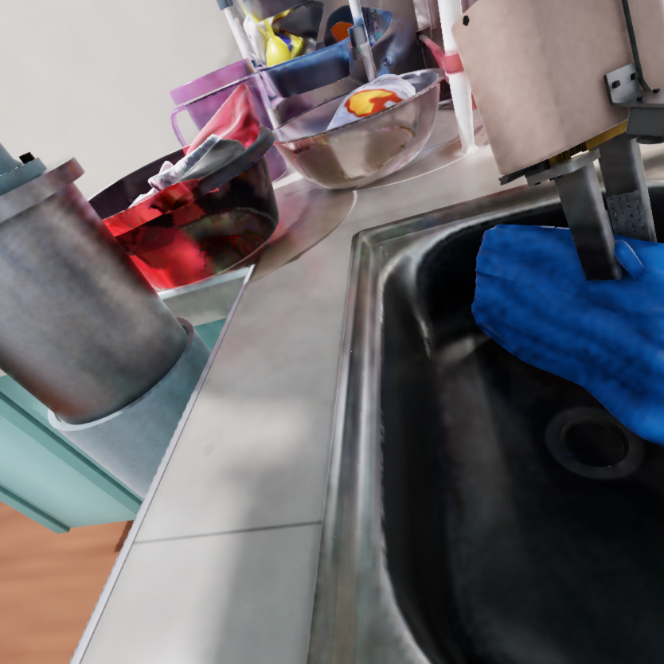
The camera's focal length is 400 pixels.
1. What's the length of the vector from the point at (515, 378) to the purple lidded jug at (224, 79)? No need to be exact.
66 cm
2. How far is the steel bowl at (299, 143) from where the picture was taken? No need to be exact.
58 cm
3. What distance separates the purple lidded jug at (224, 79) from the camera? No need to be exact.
69 cm
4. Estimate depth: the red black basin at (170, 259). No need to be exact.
52 cm
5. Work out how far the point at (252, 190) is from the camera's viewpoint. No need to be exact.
53 cm
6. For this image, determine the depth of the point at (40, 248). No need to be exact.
33 cm
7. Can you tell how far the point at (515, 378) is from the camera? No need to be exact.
42 cm
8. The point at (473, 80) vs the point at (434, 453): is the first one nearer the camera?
yep
